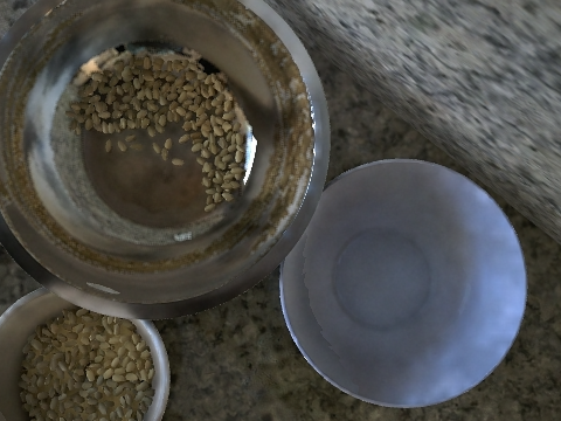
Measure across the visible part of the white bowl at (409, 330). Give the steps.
Physical size ≈ 17.0 cm
Edge pixels: (346, 392), (467, 177)
Size in the image = sqrt((467 - 346)^2 + (392 - 177)^2) = 247 px
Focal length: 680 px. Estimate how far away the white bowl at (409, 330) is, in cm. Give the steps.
Depth = focal length * physical size / size in the image = 680 * 17.0 / 247 = 46.8 cm
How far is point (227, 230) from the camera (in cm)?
51.1
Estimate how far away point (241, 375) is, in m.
0.521
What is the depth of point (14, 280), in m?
0.526
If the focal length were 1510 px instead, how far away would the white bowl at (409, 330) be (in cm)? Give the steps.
Depth = focal length * physical size / size in the image = 1510 * 17.0 / 247 = 103.9 cm
